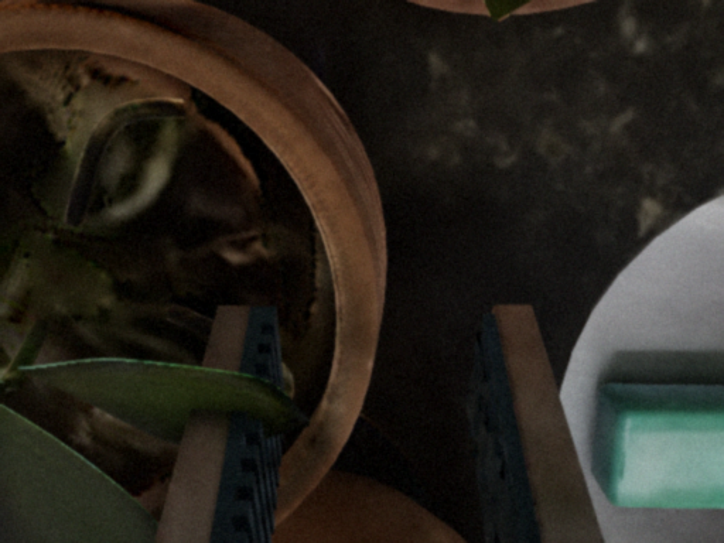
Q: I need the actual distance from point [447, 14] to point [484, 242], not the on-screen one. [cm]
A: about 6.4 cm
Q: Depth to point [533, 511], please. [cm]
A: about 8.7 cm
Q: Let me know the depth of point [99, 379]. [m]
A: about 0.099 m
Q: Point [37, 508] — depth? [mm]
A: about 103 mm
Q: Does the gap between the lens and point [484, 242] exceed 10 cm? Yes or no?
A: yes
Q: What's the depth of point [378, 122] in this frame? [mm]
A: about 205 mm
